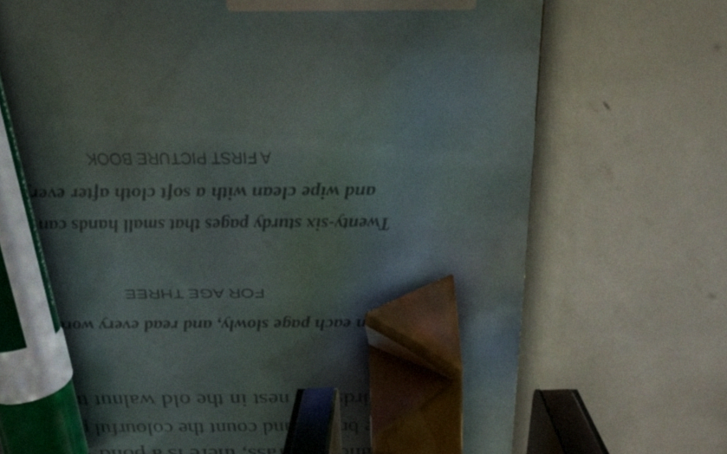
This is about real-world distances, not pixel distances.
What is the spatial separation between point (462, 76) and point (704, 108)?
0.062m

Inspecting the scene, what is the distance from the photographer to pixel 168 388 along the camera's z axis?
6.49 inches

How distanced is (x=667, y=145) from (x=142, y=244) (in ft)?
0.417

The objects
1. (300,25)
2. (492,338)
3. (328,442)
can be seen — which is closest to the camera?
(328,442)

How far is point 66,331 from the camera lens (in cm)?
16.1

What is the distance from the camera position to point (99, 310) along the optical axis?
0.521ft

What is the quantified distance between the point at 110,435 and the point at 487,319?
0.102 m

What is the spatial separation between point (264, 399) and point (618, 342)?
3.74 inches

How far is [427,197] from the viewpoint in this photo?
0.148 meters

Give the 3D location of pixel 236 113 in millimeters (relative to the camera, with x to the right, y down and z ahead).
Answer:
(-27, -24, 144)

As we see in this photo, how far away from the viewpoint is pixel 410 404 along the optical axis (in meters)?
0.142

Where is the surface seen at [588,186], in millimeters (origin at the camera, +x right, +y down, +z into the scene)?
(56, -10, 161)

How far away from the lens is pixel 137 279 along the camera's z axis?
0.512 ft

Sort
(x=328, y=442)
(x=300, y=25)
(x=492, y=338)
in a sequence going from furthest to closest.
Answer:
(x=492, y=338) → (x=300, y=25) → (x=328, y=442)

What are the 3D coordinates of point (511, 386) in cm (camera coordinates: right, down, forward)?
(3.7, 4.0, 16.2)

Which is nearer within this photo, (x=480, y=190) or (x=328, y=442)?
(x=328, y=442)

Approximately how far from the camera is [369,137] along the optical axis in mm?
144

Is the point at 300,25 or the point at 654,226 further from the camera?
the point at 654,226

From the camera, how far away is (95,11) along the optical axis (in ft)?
0.454

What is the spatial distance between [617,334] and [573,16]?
0.082m

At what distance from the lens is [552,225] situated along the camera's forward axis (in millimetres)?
164

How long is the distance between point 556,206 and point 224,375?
0.093 metres
